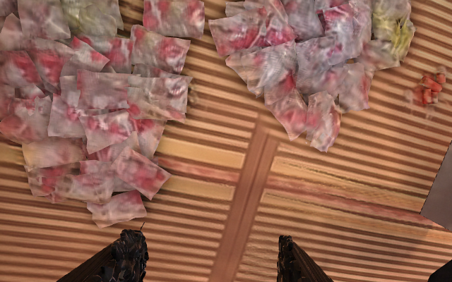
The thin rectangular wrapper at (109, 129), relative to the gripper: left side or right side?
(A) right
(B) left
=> (B) left
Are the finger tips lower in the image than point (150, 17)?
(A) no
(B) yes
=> (B) yes
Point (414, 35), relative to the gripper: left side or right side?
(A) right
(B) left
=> (A) right
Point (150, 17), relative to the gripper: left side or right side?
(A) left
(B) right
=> (A) left
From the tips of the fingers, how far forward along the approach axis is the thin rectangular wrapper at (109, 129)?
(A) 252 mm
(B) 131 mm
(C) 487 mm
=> (B) 131 mm
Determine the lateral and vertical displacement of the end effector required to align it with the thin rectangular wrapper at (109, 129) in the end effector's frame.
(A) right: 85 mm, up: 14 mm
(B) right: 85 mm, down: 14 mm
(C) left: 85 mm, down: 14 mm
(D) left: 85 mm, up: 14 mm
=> (C) left: 85 mm, down: 14 mm
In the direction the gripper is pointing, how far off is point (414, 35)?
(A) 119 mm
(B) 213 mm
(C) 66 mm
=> (B) 213 mm
